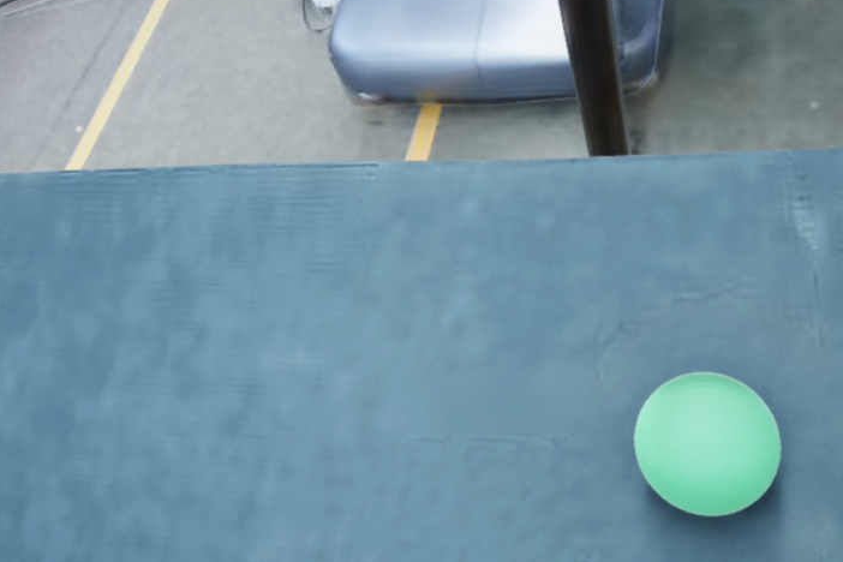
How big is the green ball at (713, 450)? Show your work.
Physical size ≈ 5.7 cm
Edge pixels: (654, 391), (759, 496)
Size in the image = √((759 - 654)² + (496 - 391)²) = 148 px
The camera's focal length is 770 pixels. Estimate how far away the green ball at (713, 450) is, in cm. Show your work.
Distance = focal length · physical size / size in the image = 770 · 5.7 / 148 = 29.7 cm
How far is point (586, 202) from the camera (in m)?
0.43
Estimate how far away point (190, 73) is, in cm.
175.8
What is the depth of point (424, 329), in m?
0.42
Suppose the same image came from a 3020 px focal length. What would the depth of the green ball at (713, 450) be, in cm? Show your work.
Distance = focal length · physical size / size in the image = 3020 · 5.7 / 148 = 116.3 cm
